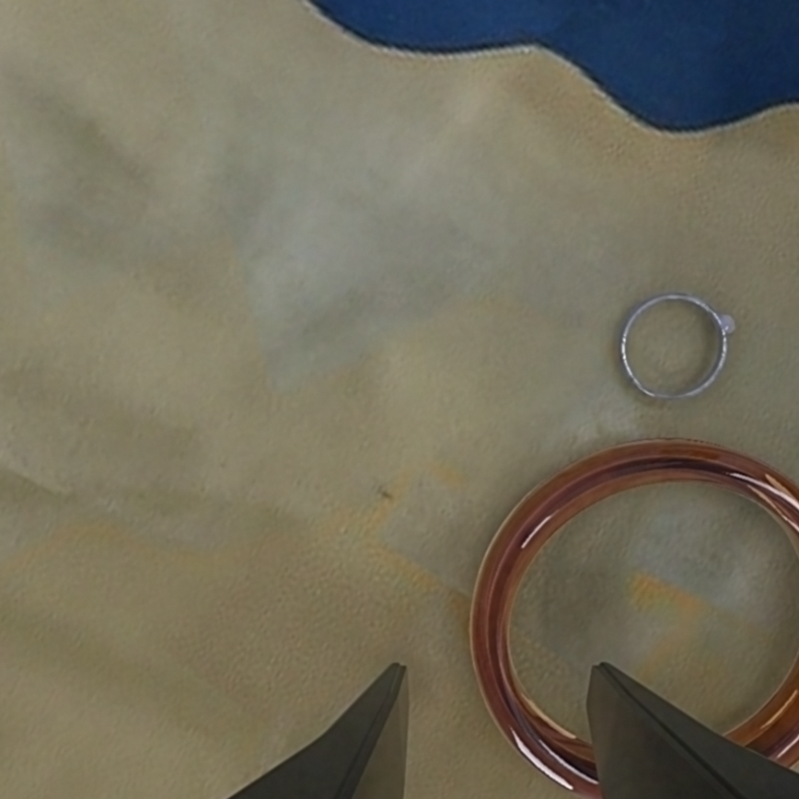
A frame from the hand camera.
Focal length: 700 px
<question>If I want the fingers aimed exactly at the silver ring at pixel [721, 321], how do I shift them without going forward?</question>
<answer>right by 4.3cm, up by 4.4cm</answer>
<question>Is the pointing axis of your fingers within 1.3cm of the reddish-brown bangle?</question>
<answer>no</answer>
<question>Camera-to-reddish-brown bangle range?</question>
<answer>12.6cm</answer>
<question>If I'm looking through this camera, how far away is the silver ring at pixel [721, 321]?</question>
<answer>13.3cm</answer>
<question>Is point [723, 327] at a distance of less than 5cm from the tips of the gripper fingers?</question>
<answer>no</answer>
